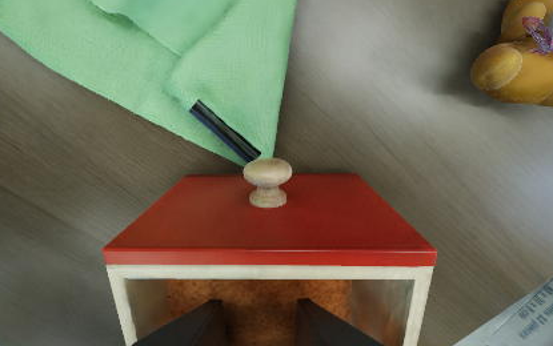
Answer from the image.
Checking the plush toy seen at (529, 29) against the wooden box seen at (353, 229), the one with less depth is the wooden box.
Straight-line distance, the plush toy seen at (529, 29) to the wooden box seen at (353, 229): 11.8 cm.
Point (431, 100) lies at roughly 16.4 cm from the camera.
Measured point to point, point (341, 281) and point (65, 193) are 19.6 cm apart.
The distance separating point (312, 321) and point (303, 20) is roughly 15.3 cm.
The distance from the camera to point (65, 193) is 18.1 cm.
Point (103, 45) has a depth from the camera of 15.2 cm.
